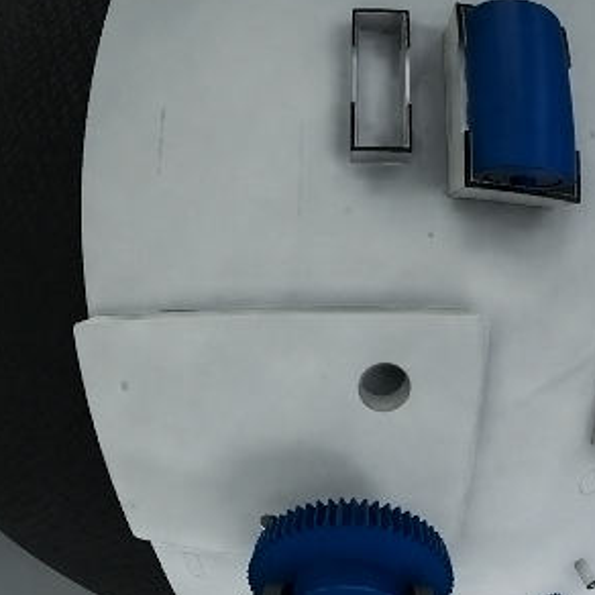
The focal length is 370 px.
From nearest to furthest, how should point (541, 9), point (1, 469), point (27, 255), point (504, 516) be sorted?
point (541, 9) → point (504, 516) → point (27, 255) → point (1, 469)

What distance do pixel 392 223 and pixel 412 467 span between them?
0.084m

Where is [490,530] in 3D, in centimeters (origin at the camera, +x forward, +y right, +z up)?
(12.5, 8.5, -10.4)

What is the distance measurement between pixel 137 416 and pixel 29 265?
0.100 m

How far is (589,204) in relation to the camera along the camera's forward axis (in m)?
0.102

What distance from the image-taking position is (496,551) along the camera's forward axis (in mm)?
125

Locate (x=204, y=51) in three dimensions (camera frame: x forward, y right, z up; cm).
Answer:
(12.0, -3.9, 9.6)

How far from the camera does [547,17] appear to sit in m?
0.069

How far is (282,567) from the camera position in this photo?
8.3 cm

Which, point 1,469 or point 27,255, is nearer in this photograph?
point 27,255

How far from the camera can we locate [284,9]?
112 mm

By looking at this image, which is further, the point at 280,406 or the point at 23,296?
the point at 23,296

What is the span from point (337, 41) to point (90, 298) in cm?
13.6

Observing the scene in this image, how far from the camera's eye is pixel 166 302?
134mm

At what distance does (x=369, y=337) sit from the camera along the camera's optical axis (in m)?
0.109

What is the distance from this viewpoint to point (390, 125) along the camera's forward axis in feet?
0.369

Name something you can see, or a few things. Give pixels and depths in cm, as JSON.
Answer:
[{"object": "large blue cylinder", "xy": [518, 119], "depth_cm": 7.7}, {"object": "large blue gear", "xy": [371, 545], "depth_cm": 7.7}]

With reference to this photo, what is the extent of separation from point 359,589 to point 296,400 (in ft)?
0.204
